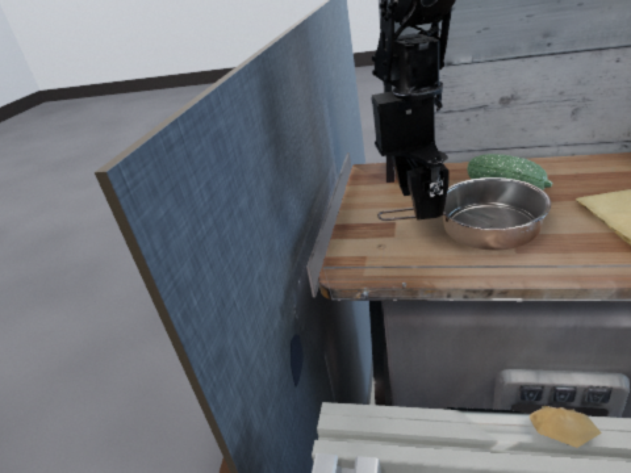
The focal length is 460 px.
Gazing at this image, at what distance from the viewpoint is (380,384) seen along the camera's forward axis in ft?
1.67

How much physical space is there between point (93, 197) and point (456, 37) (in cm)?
187.3

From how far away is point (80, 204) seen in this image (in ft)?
6.46

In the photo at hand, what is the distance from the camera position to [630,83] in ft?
1.60

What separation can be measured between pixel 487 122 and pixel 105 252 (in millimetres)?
1396

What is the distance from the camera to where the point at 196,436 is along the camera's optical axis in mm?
905

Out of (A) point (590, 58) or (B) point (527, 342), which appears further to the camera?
(A) point (590, 58)

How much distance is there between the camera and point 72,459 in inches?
35.67

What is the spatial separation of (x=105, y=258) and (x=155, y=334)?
0.50 m

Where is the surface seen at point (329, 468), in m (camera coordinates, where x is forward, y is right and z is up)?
(0.276, 0.008, -0.138)

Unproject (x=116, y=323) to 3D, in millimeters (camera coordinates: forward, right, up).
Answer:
(1243, -532, -234)

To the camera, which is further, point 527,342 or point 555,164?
point 555,164

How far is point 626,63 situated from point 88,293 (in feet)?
4.57

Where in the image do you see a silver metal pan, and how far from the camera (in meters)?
[477, 210], 0.471 meters

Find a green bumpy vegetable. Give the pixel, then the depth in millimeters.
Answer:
(515, 163), 464 millimeters

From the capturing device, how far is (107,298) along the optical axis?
1.35m

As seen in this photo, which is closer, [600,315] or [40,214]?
[600,315]

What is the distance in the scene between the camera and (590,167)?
0.51m

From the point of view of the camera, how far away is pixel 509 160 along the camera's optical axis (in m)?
0.47
